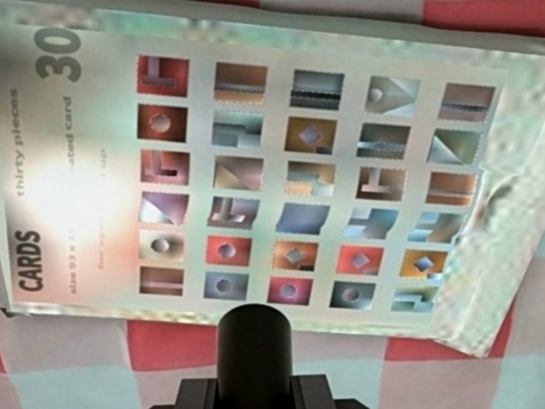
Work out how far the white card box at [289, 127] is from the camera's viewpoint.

About 21.1 centimeters.

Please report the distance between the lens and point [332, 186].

About 22.2 centimeters.

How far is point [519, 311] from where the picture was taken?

About 26.3 centimeters.

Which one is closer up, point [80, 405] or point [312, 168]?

Point [312, 168].

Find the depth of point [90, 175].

About 21.7 centimeters.

